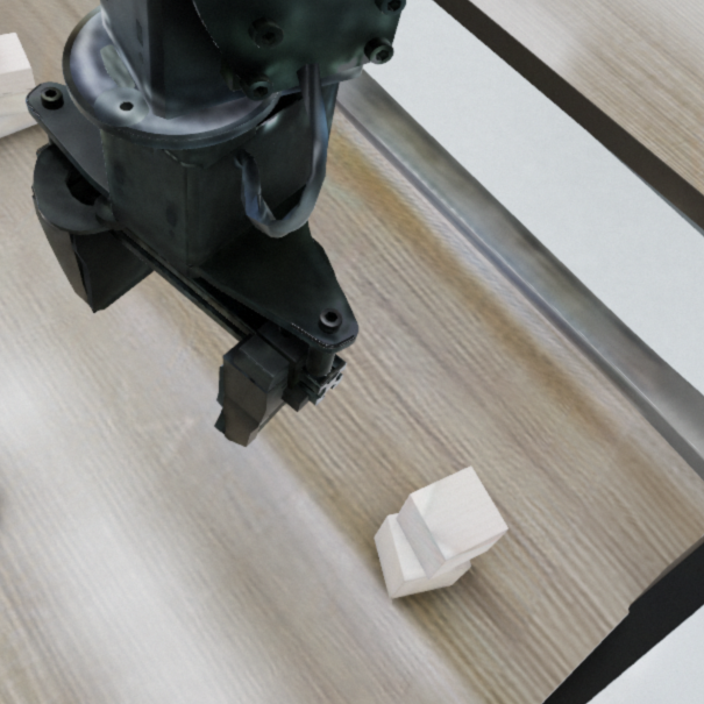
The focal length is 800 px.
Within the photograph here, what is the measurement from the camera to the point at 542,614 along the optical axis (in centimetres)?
36.2

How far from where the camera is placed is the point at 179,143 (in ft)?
0.462

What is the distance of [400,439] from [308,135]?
0.235 metres

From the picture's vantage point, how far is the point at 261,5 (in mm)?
122

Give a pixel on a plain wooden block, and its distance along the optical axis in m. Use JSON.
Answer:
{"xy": [395, 571], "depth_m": 0.341}

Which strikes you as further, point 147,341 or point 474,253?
point 474,253

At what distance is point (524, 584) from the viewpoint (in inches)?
14.49

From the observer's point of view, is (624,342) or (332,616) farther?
(624,342)

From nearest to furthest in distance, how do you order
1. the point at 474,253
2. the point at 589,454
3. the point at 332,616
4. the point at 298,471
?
the point at 332,616 < the point at 298,471 < the point at 589,454 < the point at 474,253

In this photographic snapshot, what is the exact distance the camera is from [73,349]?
0.392 meters

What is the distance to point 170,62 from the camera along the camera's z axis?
131 mm

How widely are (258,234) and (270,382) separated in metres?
0.035

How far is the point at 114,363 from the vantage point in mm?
392

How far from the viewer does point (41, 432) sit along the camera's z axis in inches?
14.52

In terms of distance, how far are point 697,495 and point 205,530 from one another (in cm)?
24.7

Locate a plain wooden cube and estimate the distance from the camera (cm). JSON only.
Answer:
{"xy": [461, 514], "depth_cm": 31.5}

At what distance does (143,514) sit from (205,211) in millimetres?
225

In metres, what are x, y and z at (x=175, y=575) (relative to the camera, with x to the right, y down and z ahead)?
(-0.076, 0.096, 0.347)

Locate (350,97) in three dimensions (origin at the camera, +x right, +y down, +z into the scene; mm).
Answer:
(-1, -161, 501)
